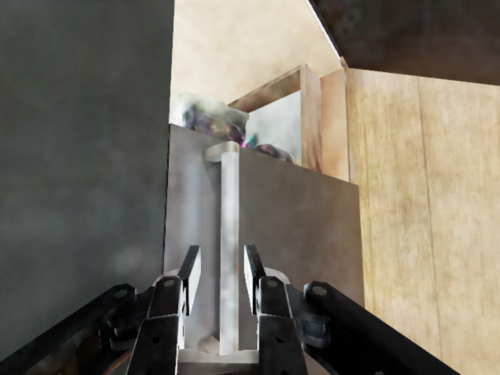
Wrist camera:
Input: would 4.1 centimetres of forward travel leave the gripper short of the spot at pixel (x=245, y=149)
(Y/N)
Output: Y
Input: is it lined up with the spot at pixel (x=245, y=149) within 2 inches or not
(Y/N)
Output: N
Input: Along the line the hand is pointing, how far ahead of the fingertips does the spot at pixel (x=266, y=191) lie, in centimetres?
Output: Still 10 centimetres.
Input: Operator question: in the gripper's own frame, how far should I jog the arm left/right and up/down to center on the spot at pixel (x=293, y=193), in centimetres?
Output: It's 10 centimetres to the right and 2 centimetres up in the gripper's frame.
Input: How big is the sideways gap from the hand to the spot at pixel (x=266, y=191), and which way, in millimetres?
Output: 53 millimetres to the right, approximately.
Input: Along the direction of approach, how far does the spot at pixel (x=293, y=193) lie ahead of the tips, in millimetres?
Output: 149 millimetres.
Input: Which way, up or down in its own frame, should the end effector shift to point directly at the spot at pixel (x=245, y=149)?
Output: In the gripper frame, pointing straight at the spot at pixel (x=245, y=149) requires the gripper to move up.
